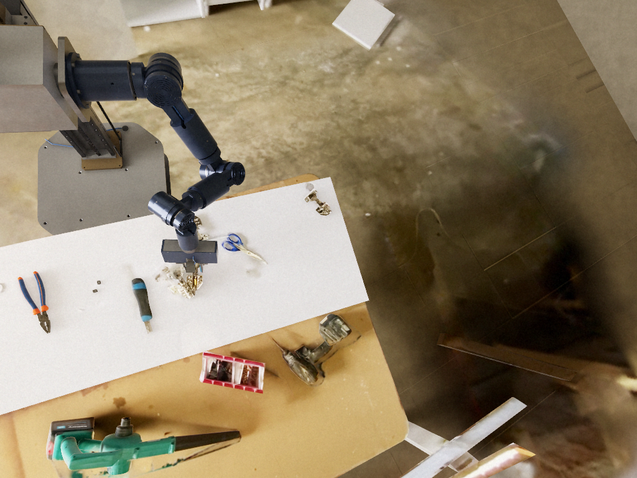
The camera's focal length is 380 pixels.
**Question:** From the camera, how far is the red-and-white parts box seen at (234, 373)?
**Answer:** ~1.21 m

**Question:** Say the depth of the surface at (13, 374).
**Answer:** ~1.14 m

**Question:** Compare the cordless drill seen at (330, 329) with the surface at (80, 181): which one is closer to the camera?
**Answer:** the cordless drill seen at (330, 329)

